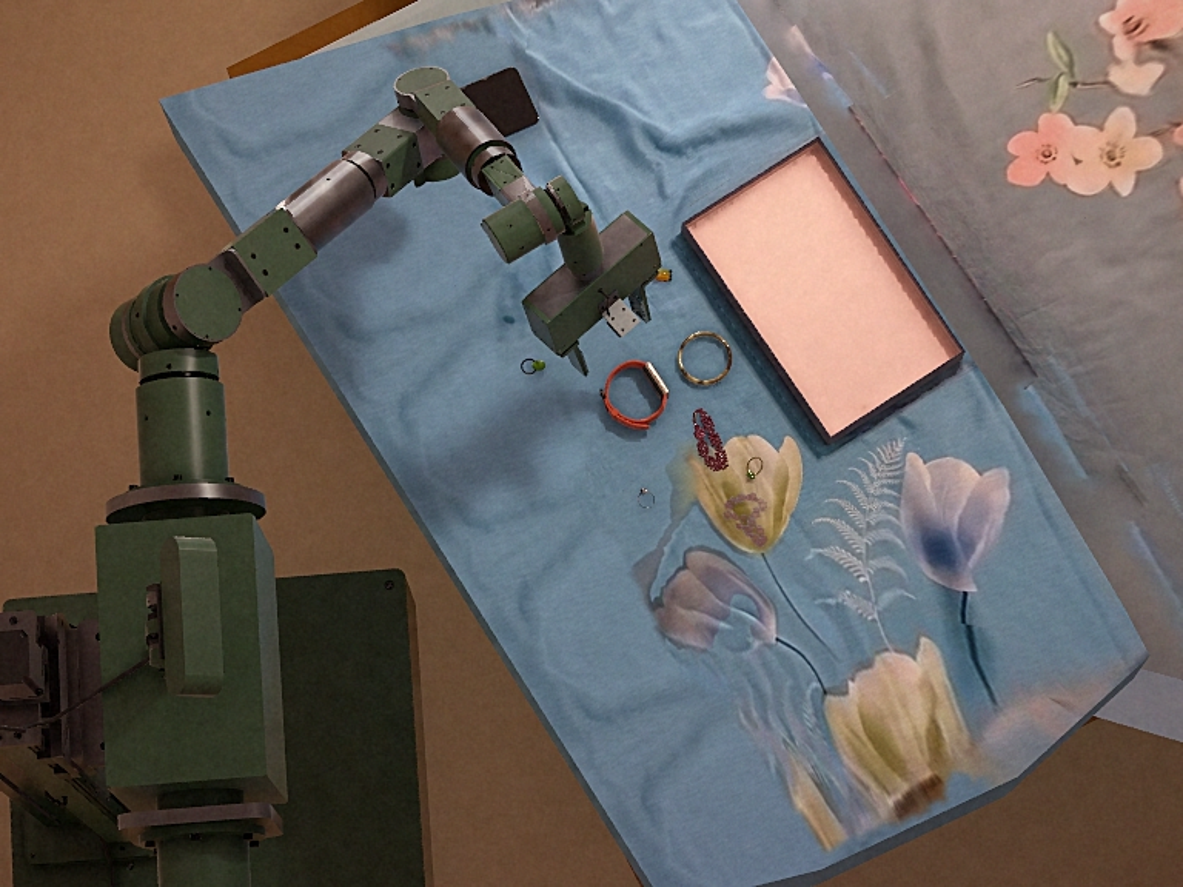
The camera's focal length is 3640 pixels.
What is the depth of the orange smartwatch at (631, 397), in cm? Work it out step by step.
Physical size: about 7.3 cm
Endpoints: (611, 418), (657, 372)
Apparent size = sqrt((657 - 611)^2 + (418 - 372)^2) = 65 px
Distance from the camera = focal length * physical size / apparent size = 3640 * 7.3 / 65 = 408.8 cm
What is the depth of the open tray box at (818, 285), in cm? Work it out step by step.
Physical size: about 30.9 cm
Endpoints: (748, 181), (897, 400)
Apparent size = sqrt((897 - 748)^2 + (400 - 181)^2) = 265 px
Distance from the camera = focal length * physical size / apparent size = 3640 * 30.9 / 265 = 424.4 cm
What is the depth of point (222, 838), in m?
3.670
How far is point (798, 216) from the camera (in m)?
4.182
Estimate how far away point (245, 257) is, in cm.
380.4
